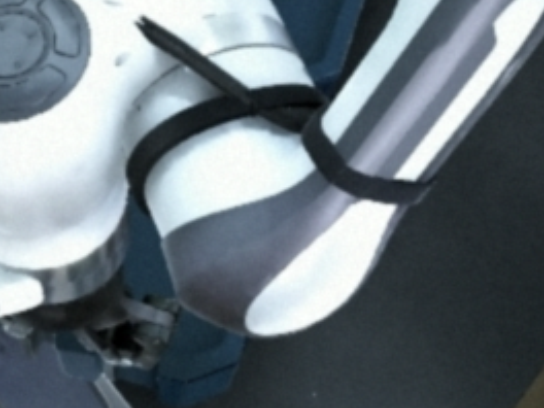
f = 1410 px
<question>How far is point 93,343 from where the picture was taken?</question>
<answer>About 83.2 centimeters</answer>
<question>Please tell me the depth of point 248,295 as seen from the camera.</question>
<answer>About 60.9 centimeters</answer>
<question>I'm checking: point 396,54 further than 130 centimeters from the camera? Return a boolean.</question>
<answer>False</answer>
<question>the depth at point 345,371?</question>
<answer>About 102.0 centimeters</answer>
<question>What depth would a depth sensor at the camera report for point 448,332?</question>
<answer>About 104.3 centimeters</answer>
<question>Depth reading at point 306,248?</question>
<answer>About 59.9 centimeters</answer>
